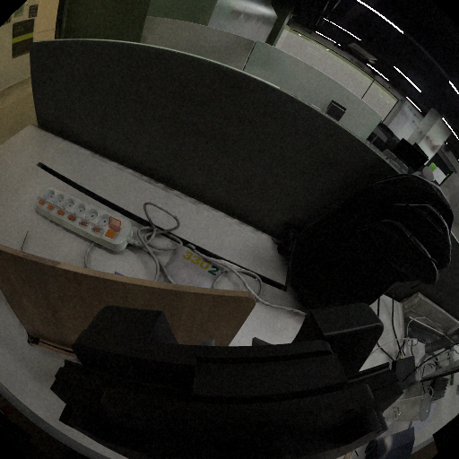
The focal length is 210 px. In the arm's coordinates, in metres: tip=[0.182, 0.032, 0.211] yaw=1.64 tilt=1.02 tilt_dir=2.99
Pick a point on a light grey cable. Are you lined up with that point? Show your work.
Light grey cable: at (157, 275)
Spot straight below the gripper: (187, 352)
Gap right in the picture ≈ -0.070 m
Gap up in the picture ≈ 0.158 m
Picture right, in the arm's axes = (cos(yaw), sin(yaw)) = (cos(1.64), sin(1.64)) = (-0.069, 0.998)
Picture up, in the arm's axes = (-sin(yaw), cos(yaw)) = (-0.998, -0.069)
Move = gap right * picture right + gap up * picture up = -0.070 * (-0.069, 0.998) + 0.158 * (-0.998, -0.069) = (-0.153, -0.081) m
Goal = tip + move = (0.182, 0.032) + (-0.153, -0.081) = (0.029, -0.049) m
Distance to move = sqrt((-0.153)^2 + (-0.081)^2) = 0.173 m
Lined up (within 0.02 m)? 0.173 >= 0.02, so no
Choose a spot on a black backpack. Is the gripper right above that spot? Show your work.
Black backpack: at (367, 237)
Spot straight below the gripper: (187, 352)
Gap right in the picture ≈ 0.340 m
Gap up in the picture ≈ 0.210 m
Picture right, in the arm's axes = (cos(yaw), sin(yaw)) = (cos(1.64), sin(1.64)) = (-0.069, 0.998)
Picture up, in the arm's axes = (-sin(yaw), cos(yaw)) = (-0.998, -0.069)
Move = gap right * picture right + gap up * picture up = 0.340 * (-0.069, 0.998) + 0.210 * (-0.998, -0.069) = (-0.233, 0.325) m
Goal = tip + move = (0.182, 0.032) + (-0.233, 0.325) = (-0.051, 0.357) m
Distance to move = sqrt((-0.233)^2 + 0.325^2) = 0.400 m
Lined up (within 0.02 m)? 0.400 >= 0.02, so no
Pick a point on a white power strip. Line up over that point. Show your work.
White power strip: at (95, 229)
Spot straight below the gripper: (187, 352)
Gap right in the picture ≈ -0.240 m
Gap up in the picture ≈ 0.233 m
Picture right, in the arm's axes = (cos(yaw), sin(yaw)) = (cos(1.64), sin(1.64)) = (-0.069, 0.998)
Picture up, in the arm's axes = (-sin(yaw), cos(yaw)) = (-0.998, -0.069)
Move = gap right * picture right + gap up * picture up = -0.240 * (-0.069, 0.998) + 0.233 * (-0.998, -0.069) = (-0.216, -0.256) m
Goal = tip + move = (0.182, 0.032) + (-0.216, -0.256) = (-0.034, -0.224) m
Distance to move = sqrt((-0.216)^2 + (-0.256)^2) = 0.335 m
Already lined up (within 0.02 m)? 0.335 >= 0.02, so no
